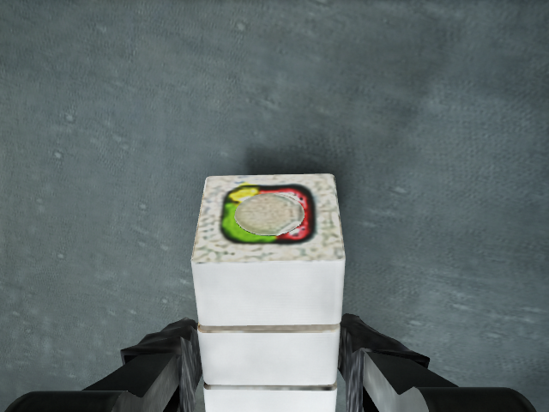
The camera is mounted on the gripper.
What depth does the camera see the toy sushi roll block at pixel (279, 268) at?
143 millimetres, roughly.
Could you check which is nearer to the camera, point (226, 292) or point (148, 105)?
Point (226, 292) is the nearer one.
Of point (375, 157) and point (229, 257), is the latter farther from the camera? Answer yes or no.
no
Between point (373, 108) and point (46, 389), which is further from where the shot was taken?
Farther: point (46, 389)
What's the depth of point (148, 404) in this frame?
127 millimetres or so.
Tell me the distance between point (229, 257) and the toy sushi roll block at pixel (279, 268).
It's about 12 millimetres.
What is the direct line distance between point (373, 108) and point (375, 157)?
Approximately 16 millimetres.
